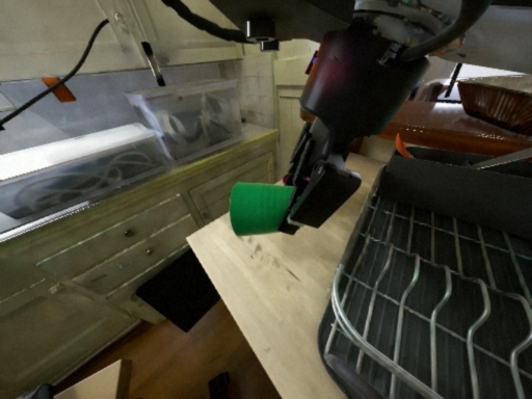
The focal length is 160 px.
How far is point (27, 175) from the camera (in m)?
0.461
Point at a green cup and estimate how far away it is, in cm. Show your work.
Pixel: (246, 202)
Edge pixels: (259, 234), (262, 184)
Span in pixels = √((262 - 259)² + (234 - 184)²) = 50 px
True span ≈ 6.3 cm
Distance = focal length × true span / span in pixels = 160 × 6.3 / 50 = 20.2 cm
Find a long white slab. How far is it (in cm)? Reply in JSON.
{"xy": [106, 143], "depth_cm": 60.1}
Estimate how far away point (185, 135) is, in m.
0.712
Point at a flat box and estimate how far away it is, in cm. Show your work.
Pixel: (43, 186)
Edge pixels: (75, 163), (85, 194)
Span in pixels = √((85 - 75)² + (194 - 163)²) = 33 px
True span ≈ 11.2 cm
Distance = focal length × true span / span in pixels = 160 × 11.2 / 33 = 54.3 cm
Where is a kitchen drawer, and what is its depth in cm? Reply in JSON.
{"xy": [107, 274], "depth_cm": 65.1}
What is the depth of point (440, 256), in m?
0.266
